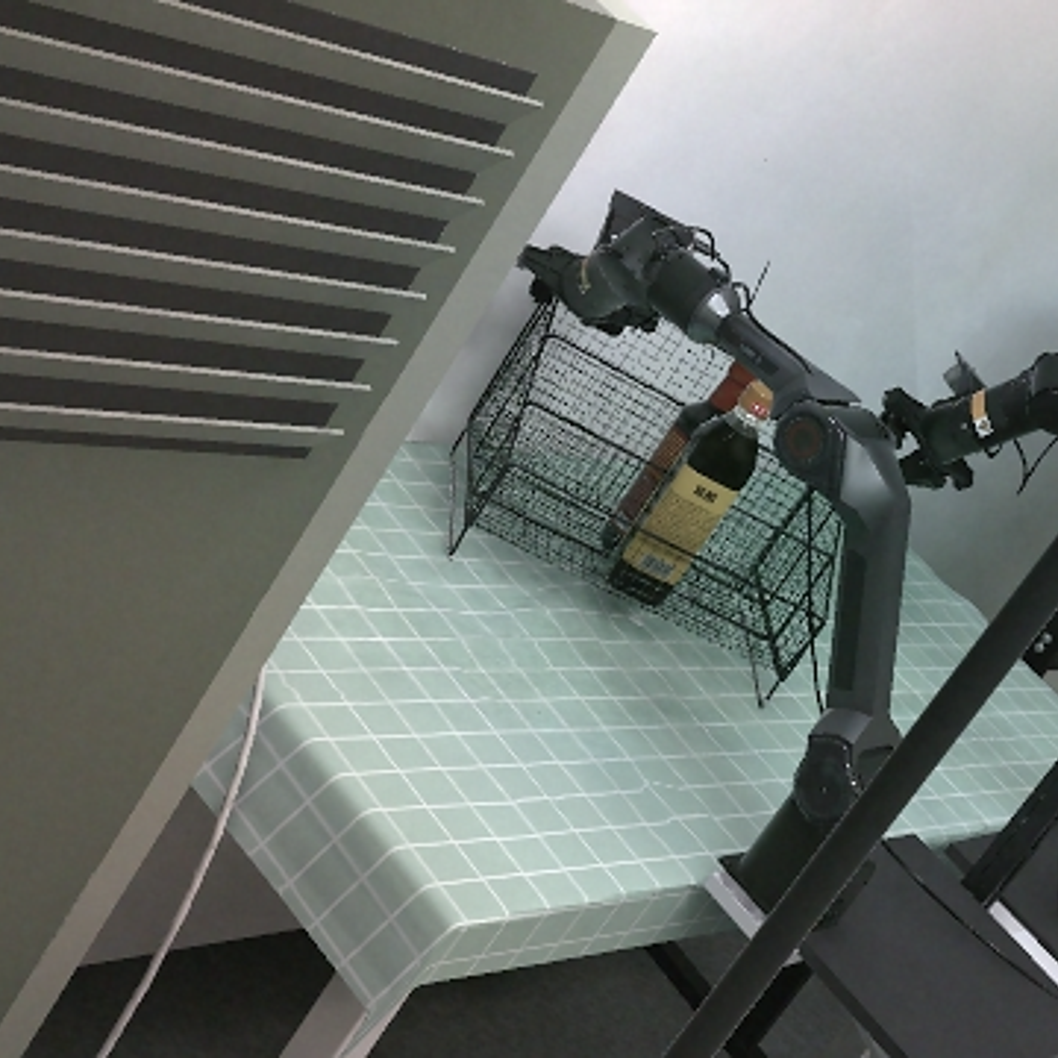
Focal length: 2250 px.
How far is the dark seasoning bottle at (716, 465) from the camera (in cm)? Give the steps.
Physical size ≈ 6.7 cm
Edge pixels: (685, 445), (744, 484)
Apparent size = √((744 − 685)² + (484 − 445)²) = 71 px
Depth = focal length × physical size ÷ apparent size = 2250 × 6.7 ÷ 71 = 212.3 cm
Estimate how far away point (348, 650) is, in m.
1.870
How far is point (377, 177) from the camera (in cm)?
130.3
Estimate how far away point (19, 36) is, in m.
1.067
